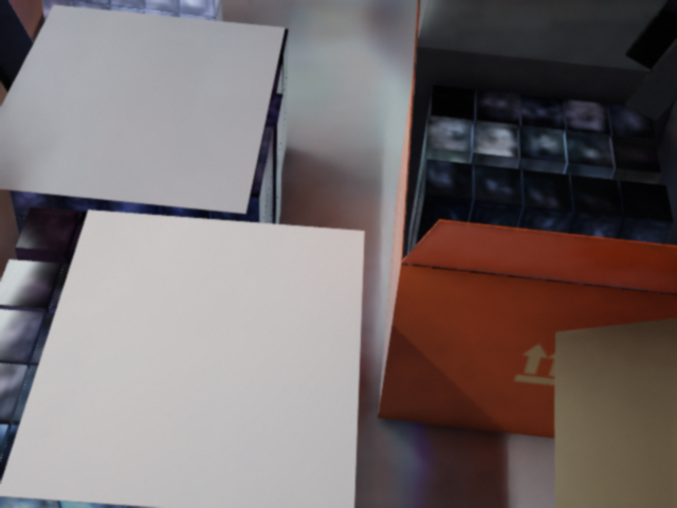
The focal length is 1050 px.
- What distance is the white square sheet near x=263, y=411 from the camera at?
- 64.0 cm
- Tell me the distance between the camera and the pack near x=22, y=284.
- 70.6 cm
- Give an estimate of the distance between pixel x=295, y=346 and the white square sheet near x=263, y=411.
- 5.6 cm
